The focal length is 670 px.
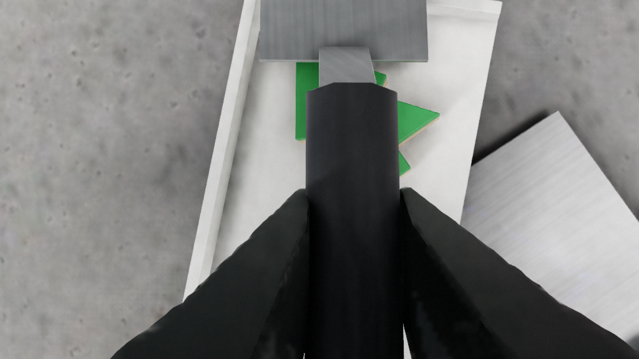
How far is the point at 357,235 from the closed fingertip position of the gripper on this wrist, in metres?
0.013

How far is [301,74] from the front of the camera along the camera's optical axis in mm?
151

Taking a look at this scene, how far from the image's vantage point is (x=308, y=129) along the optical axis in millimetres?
102

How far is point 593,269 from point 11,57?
18.5cm

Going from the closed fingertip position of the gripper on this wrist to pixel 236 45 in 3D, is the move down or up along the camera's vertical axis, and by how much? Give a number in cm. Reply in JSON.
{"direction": "up", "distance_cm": 3.7}

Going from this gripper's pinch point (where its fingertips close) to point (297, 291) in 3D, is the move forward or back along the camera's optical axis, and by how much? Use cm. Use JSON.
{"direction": "back", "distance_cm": 2.3}

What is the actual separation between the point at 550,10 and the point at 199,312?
0.515 ft

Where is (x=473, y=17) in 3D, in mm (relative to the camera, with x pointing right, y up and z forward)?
(35, 37, 153)

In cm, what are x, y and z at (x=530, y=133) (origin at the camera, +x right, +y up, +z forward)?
(5.6, 1.2, 17.8)

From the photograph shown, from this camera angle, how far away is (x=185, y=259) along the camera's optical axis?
0.660ft

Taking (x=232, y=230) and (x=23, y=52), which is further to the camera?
(x=23, y=52)

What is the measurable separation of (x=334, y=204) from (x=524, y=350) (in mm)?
40

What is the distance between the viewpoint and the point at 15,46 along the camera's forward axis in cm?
21.5

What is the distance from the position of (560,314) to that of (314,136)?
0.150ft

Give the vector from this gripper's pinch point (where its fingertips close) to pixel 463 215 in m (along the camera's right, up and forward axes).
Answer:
(0.033, -0.003, 0.072)

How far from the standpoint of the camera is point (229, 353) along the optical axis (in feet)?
0.200

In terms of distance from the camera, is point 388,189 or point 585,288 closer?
point 388,189

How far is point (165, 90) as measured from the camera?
20.6cm

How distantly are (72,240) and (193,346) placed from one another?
15.9 centimetres

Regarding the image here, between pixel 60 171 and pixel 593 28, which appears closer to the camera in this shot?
pixel 593 28

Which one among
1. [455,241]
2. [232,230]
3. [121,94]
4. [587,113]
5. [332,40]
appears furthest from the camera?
[121,94]

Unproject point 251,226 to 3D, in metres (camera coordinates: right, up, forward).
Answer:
(-0.016, -0.011, 0.159)

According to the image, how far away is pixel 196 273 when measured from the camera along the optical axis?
153 millimetres

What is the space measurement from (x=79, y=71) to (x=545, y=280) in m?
0.151

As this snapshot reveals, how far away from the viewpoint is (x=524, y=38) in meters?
0.191

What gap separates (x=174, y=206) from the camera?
0.203m

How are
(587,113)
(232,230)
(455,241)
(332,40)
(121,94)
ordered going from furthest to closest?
(121,94)
(587,113)
(232,230)
(332,40)
(455,241)
